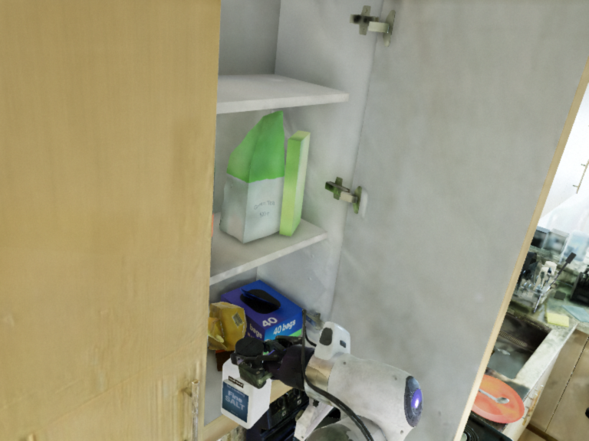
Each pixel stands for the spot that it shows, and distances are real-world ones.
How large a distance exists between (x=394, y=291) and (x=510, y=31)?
49.5 cm

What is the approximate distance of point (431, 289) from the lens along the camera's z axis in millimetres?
828

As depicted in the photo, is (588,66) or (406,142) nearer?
(588,66)

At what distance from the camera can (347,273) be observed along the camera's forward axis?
1059mm

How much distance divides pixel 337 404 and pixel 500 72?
0.524 meters

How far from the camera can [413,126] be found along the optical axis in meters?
0.822

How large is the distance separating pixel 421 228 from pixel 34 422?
659 mm

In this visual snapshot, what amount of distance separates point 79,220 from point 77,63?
18.2cm

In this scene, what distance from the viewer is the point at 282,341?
0.925 meters

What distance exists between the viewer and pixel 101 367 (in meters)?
0.671

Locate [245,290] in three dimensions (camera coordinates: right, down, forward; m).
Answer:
(-0.130, 0.188, 1.254)

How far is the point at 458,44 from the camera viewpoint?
71.9cm

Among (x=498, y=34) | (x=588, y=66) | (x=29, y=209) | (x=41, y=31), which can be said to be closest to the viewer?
(x=41, y=31)

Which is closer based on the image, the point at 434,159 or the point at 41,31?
the point at 41,31

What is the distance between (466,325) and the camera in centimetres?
76.5

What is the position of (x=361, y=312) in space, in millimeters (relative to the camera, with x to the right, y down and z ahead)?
(147, 202, 1025)

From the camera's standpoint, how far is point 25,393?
59.7 centimetres

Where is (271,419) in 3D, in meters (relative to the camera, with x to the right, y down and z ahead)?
(-0.075, 0.639, 1.500)

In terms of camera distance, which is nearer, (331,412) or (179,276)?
(179,276)

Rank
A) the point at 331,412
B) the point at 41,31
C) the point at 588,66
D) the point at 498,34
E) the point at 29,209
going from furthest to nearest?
the point at 331,412, the point at 498,34, the point at 588,66, the point at 29,209, the point at 41,31

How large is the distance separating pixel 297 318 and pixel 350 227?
12.17 inches

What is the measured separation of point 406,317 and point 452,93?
41.8 centimetres

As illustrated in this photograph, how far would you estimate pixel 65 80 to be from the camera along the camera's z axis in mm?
496
